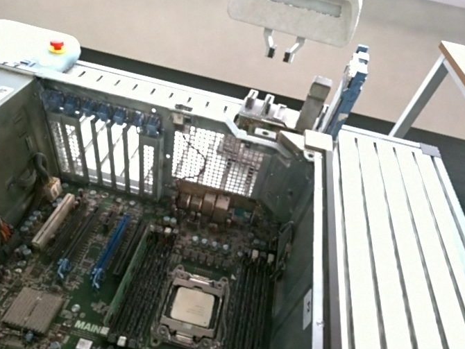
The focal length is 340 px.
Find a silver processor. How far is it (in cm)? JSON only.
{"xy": [193, 309], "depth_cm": 36.9}
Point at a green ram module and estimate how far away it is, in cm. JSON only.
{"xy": [141, 248], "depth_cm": 39.7}
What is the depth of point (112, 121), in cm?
40.9
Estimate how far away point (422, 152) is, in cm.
70.0
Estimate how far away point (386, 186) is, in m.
0.61
